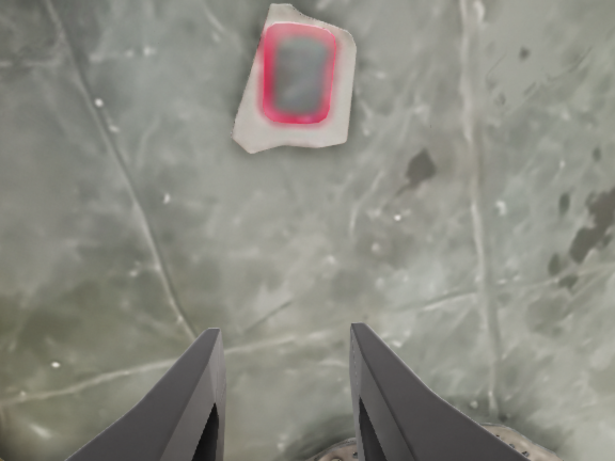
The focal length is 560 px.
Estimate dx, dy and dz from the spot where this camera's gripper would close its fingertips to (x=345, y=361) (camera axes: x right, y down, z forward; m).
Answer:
(0.020, 0.029, 0.113)

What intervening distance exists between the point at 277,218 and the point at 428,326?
78mm

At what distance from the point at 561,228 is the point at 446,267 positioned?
4.3cm

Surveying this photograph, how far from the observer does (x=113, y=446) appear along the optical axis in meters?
0.068

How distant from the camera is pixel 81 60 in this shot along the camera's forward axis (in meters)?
0.162

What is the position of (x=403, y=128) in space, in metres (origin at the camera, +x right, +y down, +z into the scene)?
(0.031, -0.033, 0.180)

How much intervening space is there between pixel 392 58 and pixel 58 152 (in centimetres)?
10.7

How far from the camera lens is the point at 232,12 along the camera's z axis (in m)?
0.159

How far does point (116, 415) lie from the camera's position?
0.234 m

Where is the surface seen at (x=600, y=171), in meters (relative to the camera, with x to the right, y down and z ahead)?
(0.102, -0.021, 0.192)

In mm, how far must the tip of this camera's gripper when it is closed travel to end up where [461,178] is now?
103

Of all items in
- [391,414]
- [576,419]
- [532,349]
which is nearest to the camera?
[391,414]

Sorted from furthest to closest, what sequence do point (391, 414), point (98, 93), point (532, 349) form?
1. point (532, 349)
2. point (98, 93)
3. point (391, 414)

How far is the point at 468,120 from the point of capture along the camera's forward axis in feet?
0.590

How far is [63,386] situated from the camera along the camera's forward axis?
0.737 ft

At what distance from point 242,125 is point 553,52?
99mm

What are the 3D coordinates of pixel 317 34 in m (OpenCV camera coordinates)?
(0.003, -0.056, 0.160)

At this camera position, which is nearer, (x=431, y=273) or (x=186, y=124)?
(x=186, y=124)

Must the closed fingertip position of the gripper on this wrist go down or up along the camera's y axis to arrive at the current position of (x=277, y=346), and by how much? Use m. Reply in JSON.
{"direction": "down", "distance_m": 0.022}

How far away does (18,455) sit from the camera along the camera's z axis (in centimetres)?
24.0

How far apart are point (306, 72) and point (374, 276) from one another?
0.081 meters

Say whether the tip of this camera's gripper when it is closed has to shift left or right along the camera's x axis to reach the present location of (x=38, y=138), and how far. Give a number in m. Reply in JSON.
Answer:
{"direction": "left", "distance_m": 0.078}

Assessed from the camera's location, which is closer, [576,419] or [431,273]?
[431,273]

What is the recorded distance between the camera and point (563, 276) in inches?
8.39

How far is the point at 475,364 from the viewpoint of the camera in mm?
233

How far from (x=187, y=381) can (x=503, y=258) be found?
153 mm

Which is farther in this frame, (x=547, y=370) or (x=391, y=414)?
(x=547, y=370)
